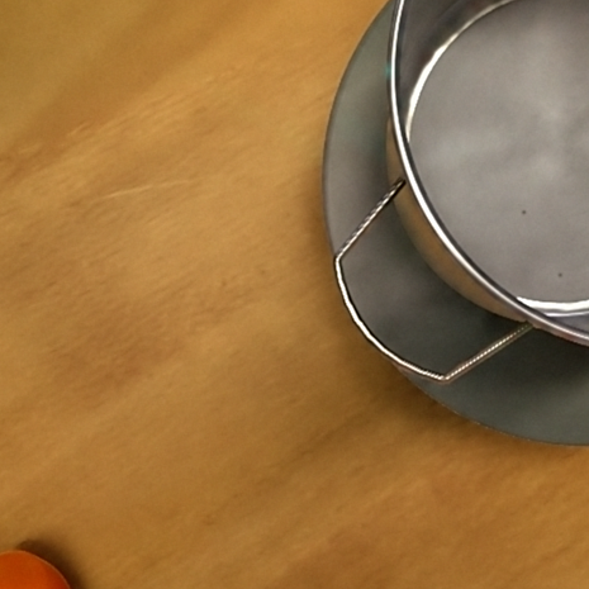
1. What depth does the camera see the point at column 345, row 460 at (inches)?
~9.4 in
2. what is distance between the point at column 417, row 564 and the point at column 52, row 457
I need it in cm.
~12.8 cm
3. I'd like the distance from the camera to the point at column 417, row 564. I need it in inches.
~9.4 in
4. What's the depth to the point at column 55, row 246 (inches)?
~9.8 in
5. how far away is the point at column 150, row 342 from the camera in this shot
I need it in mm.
~246 mm
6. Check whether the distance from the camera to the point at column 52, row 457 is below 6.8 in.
no
